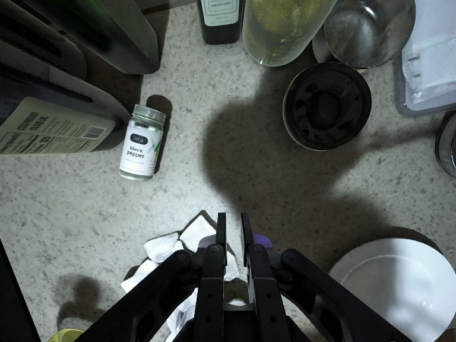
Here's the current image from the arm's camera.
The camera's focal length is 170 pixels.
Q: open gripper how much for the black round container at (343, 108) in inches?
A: 4.1 in
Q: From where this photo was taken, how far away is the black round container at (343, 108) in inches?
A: 8.2 in
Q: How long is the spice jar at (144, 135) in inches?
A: 3.4 in
